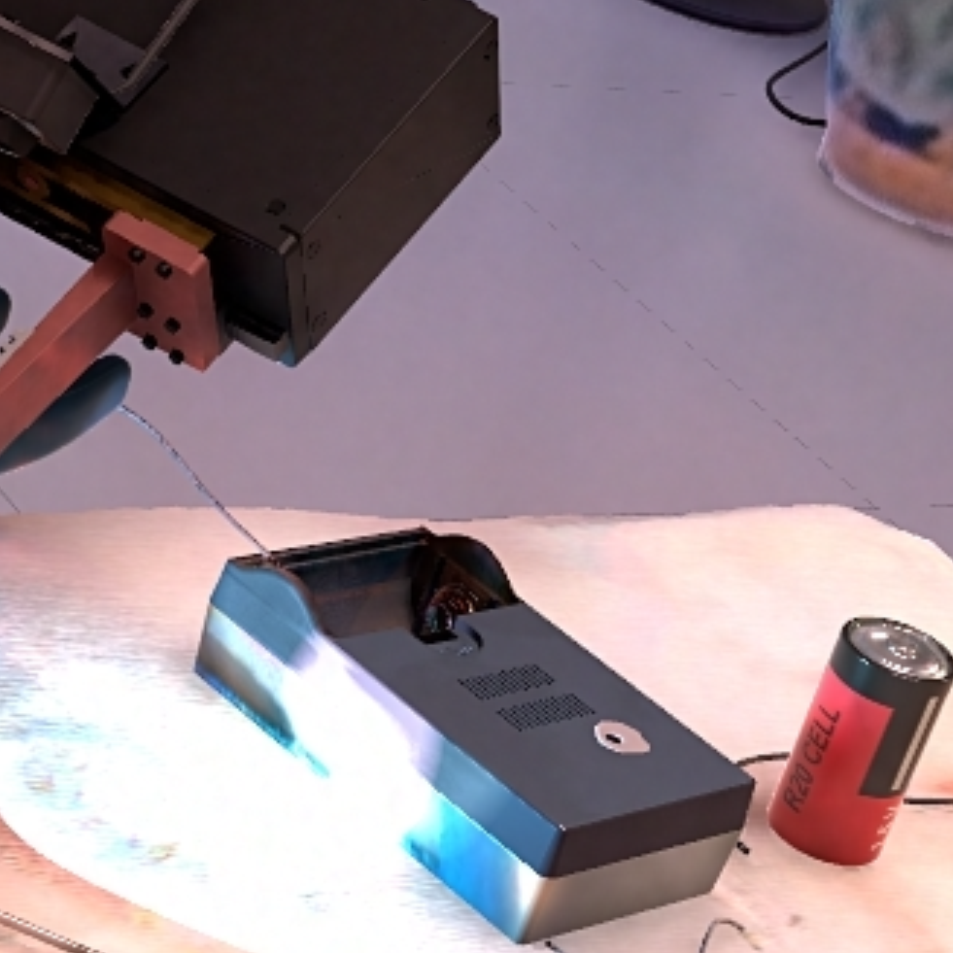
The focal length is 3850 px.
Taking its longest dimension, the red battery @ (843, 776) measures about 2.5 inches.
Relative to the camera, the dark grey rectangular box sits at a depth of 36.0 inches.
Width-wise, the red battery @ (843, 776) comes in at 1.2 inches.
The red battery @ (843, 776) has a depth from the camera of 38.7 inches.
